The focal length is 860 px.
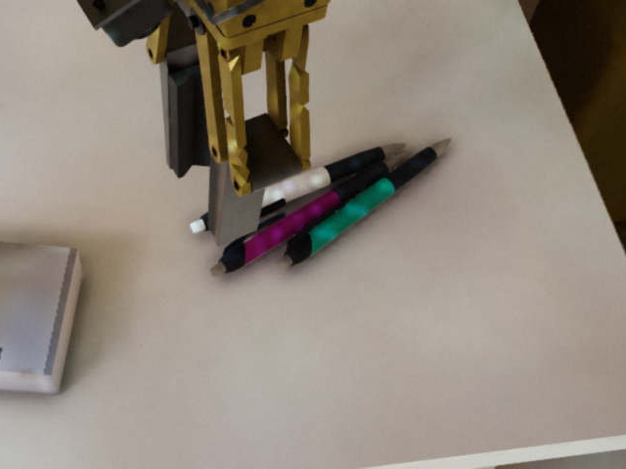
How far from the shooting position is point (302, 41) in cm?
30.2

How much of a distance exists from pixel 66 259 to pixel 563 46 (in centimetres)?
59.1

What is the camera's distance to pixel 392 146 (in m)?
0.500

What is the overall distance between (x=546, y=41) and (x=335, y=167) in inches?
18.74

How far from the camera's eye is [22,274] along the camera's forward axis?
407 mm

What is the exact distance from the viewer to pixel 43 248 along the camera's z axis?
417 millimetres

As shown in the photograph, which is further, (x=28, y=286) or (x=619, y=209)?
(x=619, y=209)

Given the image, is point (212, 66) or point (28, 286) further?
point (28, 286)

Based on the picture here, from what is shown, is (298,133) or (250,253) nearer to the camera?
(298,133)

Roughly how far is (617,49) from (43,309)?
56.2 centimetres

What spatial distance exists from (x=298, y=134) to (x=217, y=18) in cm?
7.6

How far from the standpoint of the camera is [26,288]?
40.4 centimetres

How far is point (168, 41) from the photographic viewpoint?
1.195 ft

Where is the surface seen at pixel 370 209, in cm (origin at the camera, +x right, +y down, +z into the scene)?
(3.2, -1.4, 47.6)

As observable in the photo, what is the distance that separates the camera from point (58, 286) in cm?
40.7

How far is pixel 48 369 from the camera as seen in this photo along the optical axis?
385mm

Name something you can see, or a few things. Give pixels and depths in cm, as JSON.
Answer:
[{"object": "purple pen", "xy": [254, 246], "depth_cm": 44.9}, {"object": "green pen", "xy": [303, 240], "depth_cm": 45.4}, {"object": "white pen", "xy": [286, 191], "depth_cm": 47.1}]

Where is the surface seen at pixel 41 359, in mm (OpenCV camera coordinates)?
(-123, 56, 387)
